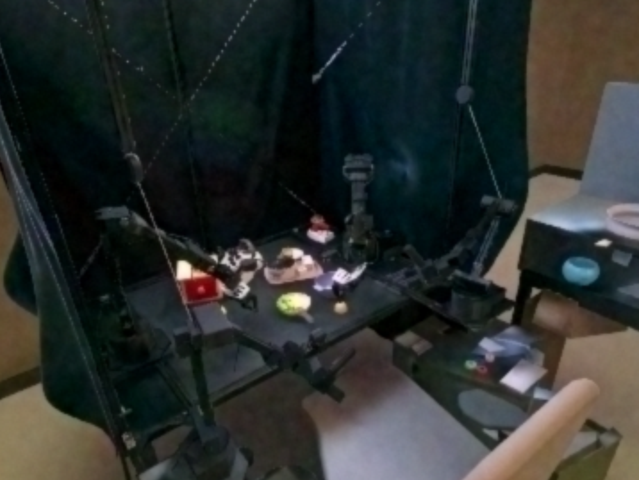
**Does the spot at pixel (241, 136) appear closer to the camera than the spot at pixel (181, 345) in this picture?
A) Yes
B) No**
B

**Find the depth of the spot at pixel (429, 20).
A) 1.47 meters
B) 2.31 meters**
A

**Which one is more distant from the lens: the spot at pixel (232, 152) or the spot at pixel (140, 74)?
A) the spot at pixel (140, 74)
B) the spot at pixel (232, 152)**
B

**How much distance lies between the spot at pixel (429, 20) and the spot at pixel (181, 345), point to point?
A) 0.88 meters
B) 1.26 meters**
B

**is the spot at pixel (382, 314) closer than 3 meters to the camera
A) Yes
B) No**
A

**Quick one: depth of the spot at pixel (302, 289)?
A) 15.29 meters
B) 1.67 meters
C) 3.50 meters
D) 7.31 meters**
B

